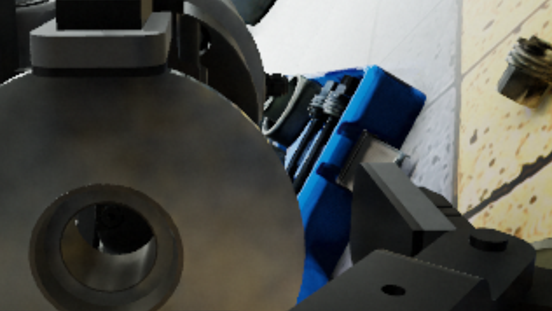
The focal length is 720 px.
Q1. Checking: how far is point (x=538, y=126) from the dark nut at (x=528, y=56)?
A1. I'd say 4.4cm.

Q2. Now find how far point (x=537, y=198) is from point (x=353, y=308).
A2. It's about 39.0cm.

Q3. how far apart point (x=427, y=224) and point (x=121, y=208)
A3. Estimated: 9.6cm.

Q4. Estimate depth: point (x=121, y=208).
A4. About 18.5cm.

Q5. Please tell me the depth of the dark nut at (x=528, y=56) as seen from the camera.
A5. Around 46.7cm.

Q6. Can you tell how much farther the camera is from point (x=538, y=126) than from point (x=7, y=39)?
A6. Looks like 21.9cm.

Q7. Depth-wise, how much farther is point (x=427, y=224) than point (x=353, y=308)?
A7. It's 3.9cm farther away.

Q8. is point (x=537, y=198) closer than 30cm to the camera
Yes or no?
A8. no

